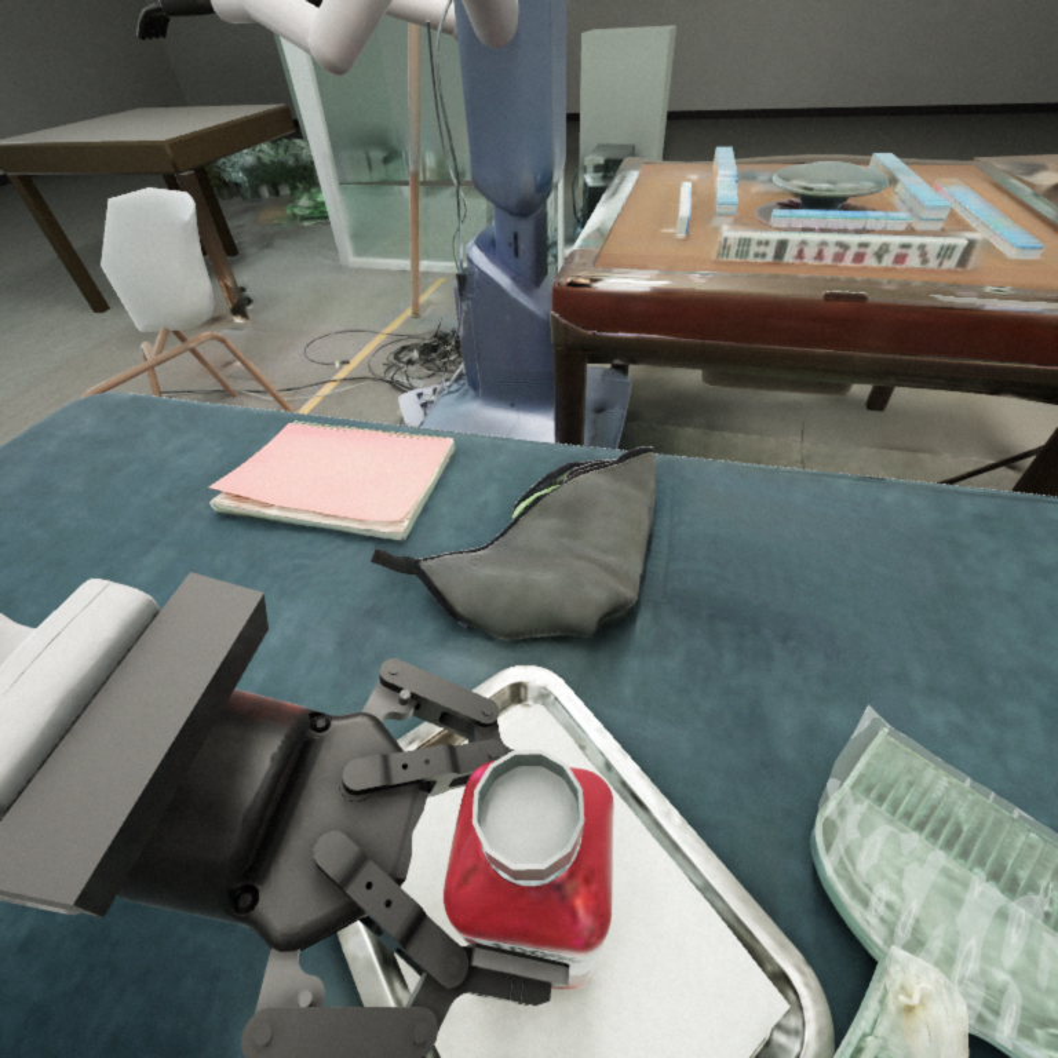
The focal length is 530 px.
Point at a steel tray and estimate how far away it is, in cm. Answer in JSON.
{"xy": [754, 929], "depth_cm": 27.7}
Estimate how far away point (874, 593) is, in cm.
44.0
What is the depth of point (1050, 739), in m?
0.352
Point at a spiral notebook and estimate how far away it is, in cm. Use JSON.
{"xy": [383, 475], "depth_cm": 55.8}
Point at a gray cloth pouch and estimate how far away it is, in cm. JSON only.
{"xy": [571, 584], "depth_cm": 40.3}
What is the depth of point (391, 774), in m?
0.214
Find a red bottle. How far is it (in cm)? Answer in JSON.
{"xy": [543, 854], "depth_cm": 16.5}
